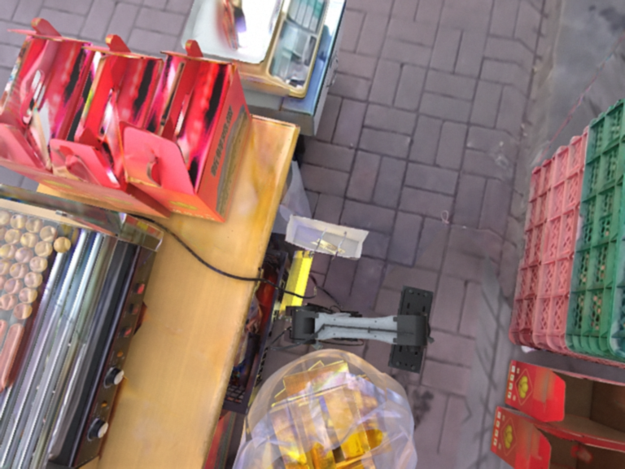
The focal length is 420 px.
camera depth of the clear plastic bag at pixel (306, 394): 105.7 centimetres.
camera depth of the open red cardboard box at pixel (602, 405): 131.3 centimetres.
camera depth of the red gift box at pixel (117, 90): 81.4 centimetres.
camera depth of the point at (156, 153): 74.2 centimetres.
